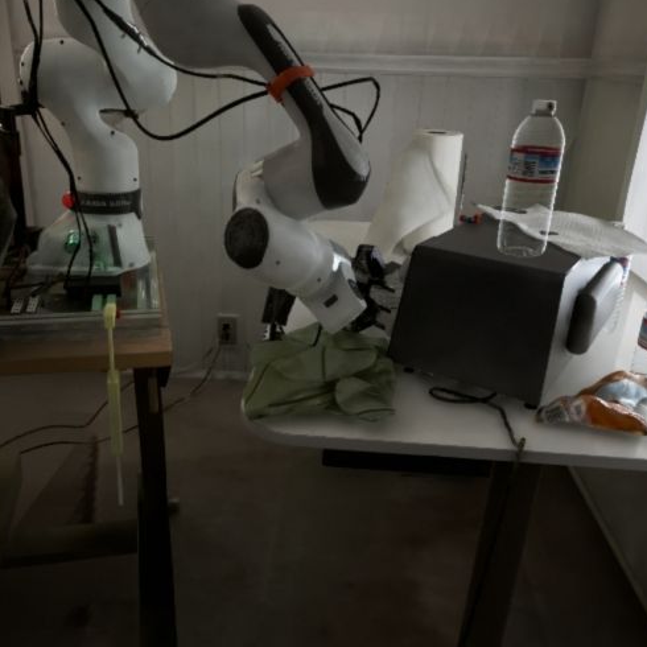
Question: what depth is the power cord at (483, 400) at
I need it in metres. Digits only.
Answer: 0.905

Question: Give the depth of the green towel at (326, 369) relative to the camera. I need it in metres. Digits only.
Answer: 0.854

Question: Which one is closer to the lens, point (361, 365) or point (234, 497), in this image?
Answer: point (361, 365)

Question: what depth is the orange snack bag at (586, 411) at
I need it in metres. Digits only.
Answer: 0.858

Question: Is the water bottle at (520, 227) farther from the camera than the paper towel at (597, 238), or is it the other way around?
Answer: paper towel

Question: distance from camera to point (367, 102) (metres)? Digits only.
Answer: 2.234

Question: Please estimate how far the orange snack bag at (586, 411) lies from the power cord at (483, 400). I need it in metres. Digits only.
Answer: 0.129

